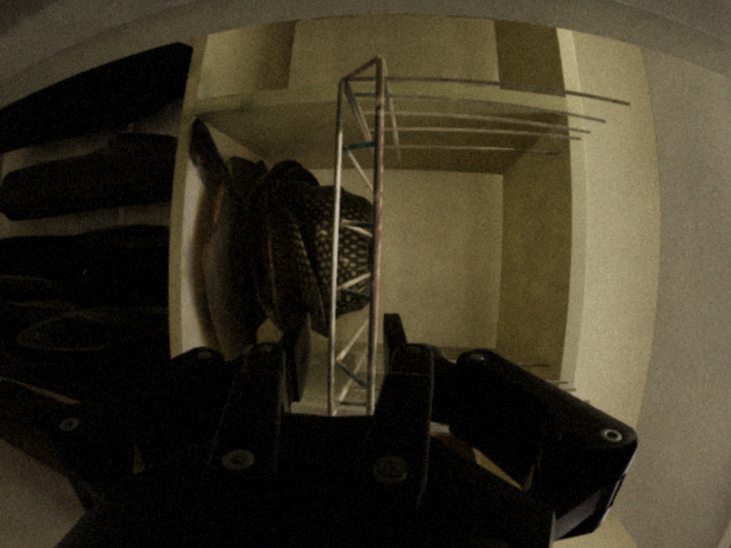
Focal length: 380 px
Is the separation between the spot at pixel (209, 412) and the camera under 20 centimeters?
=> yes
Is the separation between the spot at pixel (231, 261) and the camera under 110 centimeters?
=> yes
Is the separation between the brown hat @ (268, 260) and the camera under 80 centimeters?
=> yes
